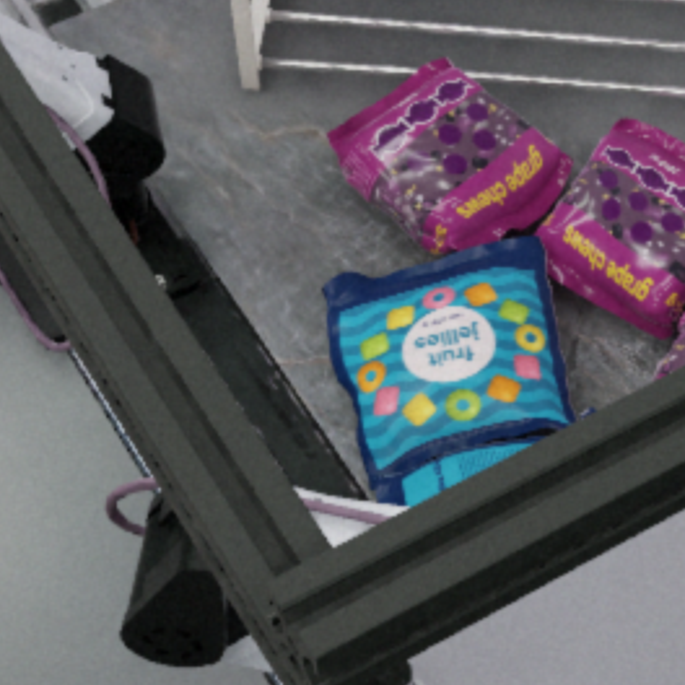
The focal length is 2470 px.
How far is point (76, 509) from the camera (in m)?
1.866
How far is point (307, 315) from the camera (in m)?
1.989
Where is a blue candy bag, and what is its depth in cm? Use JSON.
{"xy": [486, 348], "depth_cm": 190.9}
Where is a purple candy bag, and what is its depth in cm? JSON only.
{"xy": [502, 182], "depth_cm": 200.7}
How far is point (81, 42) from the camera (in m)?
2.145
